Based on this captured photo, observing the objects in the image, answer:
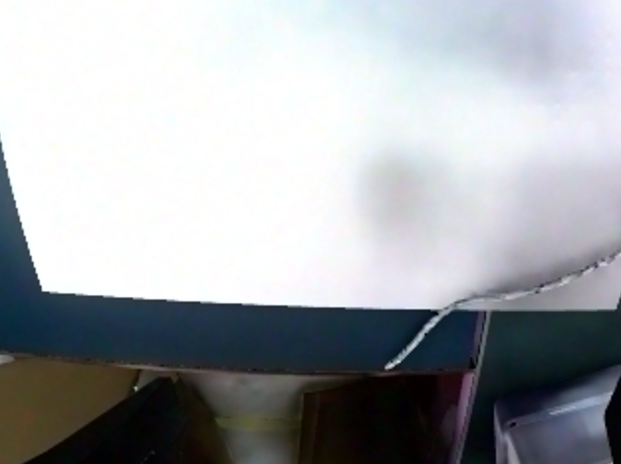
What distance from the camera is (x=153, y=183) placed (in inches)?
7.89

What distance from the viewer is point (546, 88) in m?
0.171

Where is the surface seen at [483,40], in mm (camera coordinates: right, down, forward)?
(64, -73, 166)

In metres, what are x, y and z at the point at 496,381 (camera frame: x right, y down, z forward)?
(0.101, 0.082, 0.243)

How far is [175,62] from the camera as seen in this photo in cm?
17.7

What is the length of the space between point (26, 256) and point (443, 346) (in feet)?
0.719

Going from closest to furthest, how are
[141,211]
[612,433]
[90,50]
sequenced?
[612,433] < [90,50] < [141,211]

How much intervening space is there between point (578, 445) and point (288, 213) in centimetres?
19.1

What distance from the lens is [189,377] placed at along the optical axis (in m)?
1.211

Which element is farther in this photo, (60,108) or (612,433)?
(60,108)

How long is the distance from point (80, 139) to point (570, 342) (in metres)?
0.260

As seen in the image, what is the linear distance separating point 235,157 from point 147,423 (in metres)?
0.133

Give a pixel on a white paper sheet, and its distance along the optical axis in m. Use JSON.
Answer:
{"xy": [348, 22], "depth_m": 0.168}

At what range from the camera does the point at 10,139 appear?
194 millimetres

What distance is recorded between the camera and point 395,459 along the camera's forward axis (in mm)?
940

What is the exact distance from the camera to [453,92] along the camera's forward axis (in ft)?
0.578

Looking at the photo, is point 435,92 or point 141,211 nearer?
point 435,92

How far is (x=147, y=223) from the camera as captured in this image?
20.9cm
